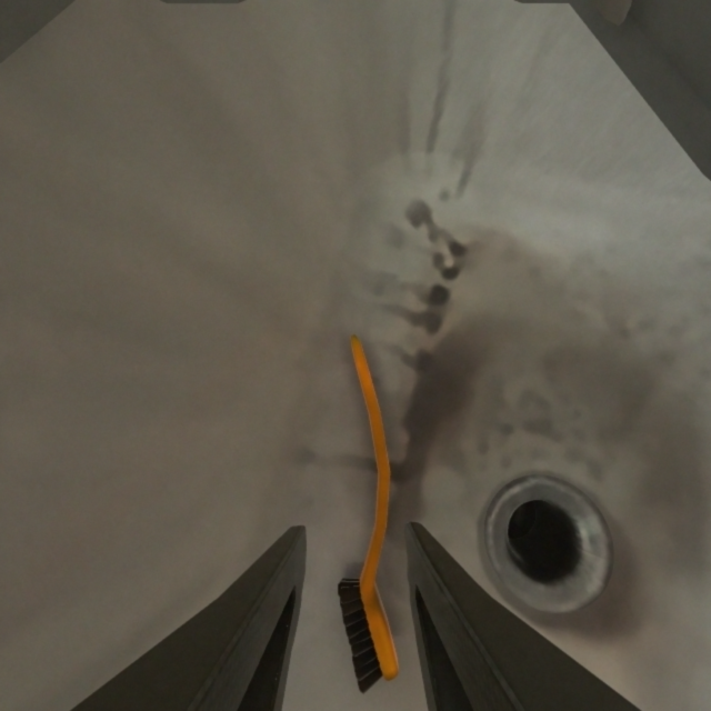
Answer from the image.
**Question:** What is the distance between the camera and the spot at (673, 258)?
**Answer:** 12.7cm

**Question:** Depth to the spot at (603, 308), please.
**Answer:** 13.1cm

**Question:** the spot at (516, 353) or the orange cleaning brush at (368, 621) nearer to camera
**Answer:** the orange cleaning brush at (368, 621)

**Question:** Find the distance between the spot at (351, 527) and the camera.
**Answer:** 11.9cm

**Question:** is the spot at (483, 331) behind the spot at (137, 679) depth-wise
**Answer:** yes

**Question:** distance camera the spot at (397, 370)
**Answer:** 13.2cm

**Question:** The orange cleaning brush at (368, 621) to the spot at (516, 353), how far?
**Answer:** 14.9cm

